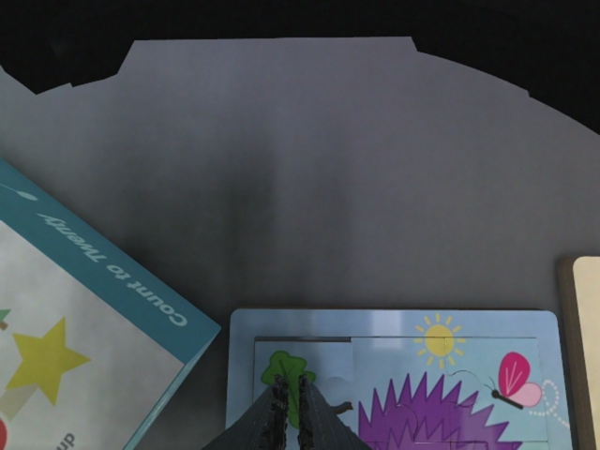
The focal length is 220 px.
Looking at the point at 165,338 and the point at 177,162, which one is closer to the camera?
the point at 165,338

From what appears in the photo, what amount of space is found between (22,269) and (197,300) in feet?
0.180

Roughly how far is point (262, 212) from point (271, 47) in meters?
0.088

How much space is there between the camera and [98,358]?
0.218 ft

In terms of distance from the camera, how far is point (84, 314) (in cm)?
6.8

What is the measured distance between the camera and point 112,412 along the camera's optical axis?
2.55 inches

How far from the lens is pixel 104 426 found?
0.064 metres

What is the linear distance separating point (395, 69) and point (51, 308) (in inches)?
6.77

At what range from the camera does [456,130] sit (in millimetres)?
113

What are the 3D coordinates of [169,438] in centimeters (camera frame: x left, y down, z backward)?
(5.6, 9.1, -9.4)

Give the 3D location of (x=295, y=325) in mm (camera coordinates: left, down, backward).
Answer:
(2, 43, -95)

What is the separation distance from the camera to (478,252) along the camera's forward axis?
10.6cm

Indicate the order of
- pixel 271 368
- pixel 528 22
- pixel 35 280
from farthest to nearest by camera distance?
pixel 271 368 → pixel 35 280 → pixel 528 22

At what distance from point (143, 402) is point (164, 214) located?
72 mm

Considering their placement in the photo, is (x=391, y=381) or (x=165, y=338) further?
(x=391, y=381)

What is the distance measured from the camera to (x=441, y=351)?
9.5cm

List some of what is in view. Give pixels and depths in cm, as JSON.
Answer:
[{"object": "hedgehog puzzle board", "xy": [307, 322], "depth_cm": 9.5}]

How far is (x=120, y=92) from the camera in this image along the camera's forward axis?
0.112m
